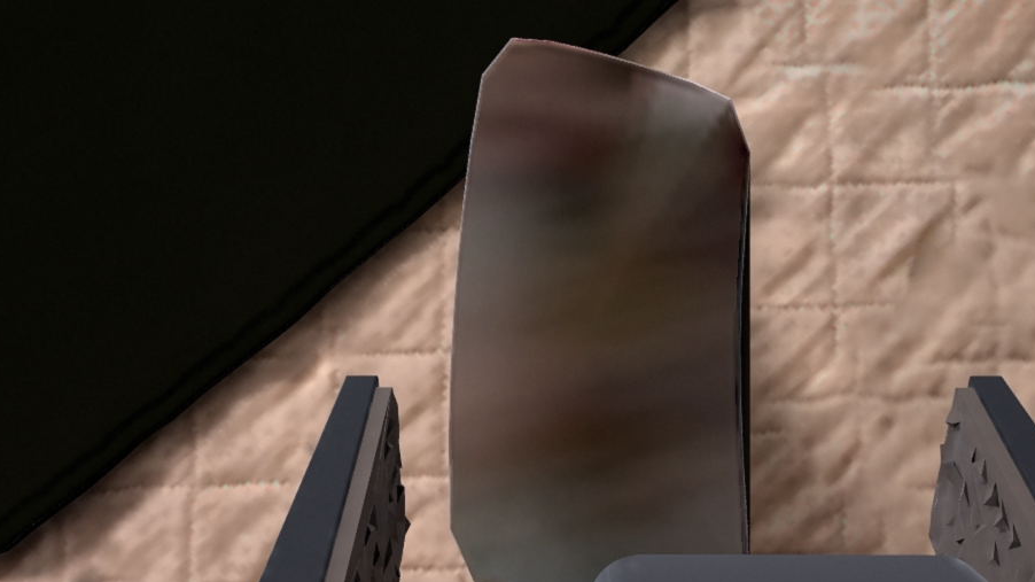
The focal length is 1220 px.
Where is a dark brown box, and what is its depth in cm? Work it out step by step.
Pixel: (653, 313)
Edge pixels: (452, 325), (750, 325)
Span in pixels = 750 − 452 = 298 px
Actual span ≈ 4.7 cm
Depth = focal length × actual span / span in pixels = 1220 × 4.7 / 298 = 19.2 cm
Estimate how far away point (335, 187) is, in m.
0.30
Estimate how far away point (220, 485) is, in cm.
30.2
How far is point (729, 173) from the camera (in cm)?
19.0
